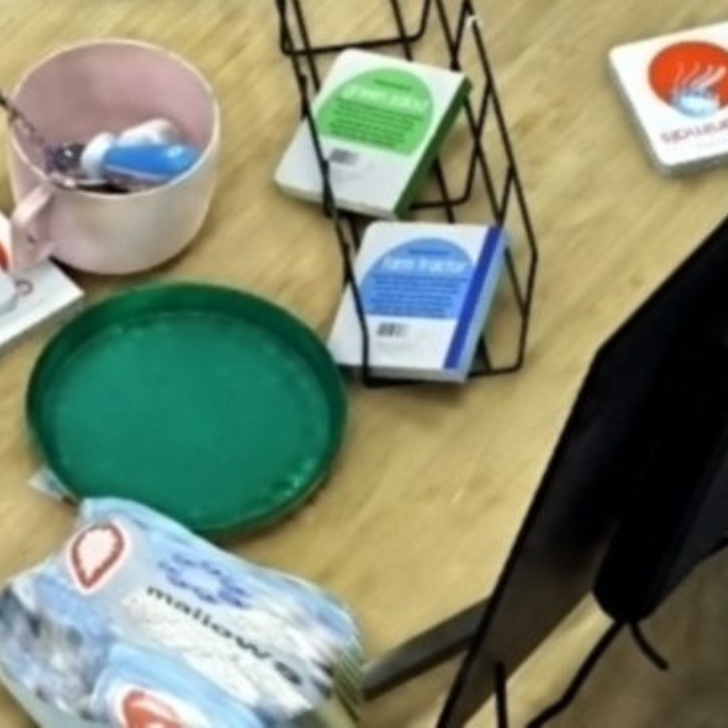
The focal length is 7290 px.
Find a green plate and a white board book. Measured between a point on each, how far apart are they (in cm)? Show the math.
Green plate: pixel (157, 405), depth ≈ 427.3 cm
White board book: pixel (369, 153), depth ≈ 436.6 cm
Gap across the image ≈ 19.4 cm
Depth gap = 436.6 - 427.3 = 9.3 cm
Straight-line distance = √(gap across the image² + depth gap²) = √(19.4² + 9.3²) = 21.5 cm
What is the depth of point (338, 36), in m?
4.479
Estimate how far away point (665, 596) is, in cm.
401.9
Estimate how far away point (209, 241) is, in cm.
436.6
